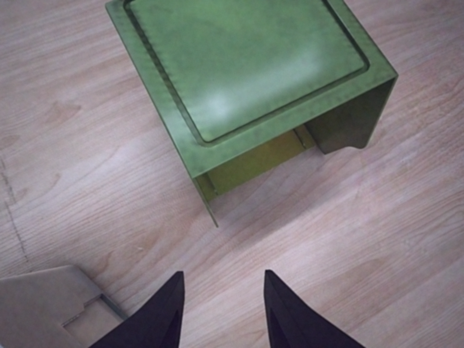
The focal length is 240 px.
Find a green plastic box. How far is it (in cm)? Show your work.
Pixel: (301, 61)
Endpoints: (159, 116), (356, 17)
Size in pixels = √((356 − 159)² + (116 − 17)²) = 220 px
Real size ≈ 13.8 cm
Distance from the camera = focal length × real size ÷ size in pixels = 240 × 13.8 ÷ 220 = 15.1 cm
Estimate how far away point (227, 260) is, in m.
0.239
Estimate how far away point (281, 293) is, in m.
0.081
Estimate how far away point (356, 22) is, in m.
0.153
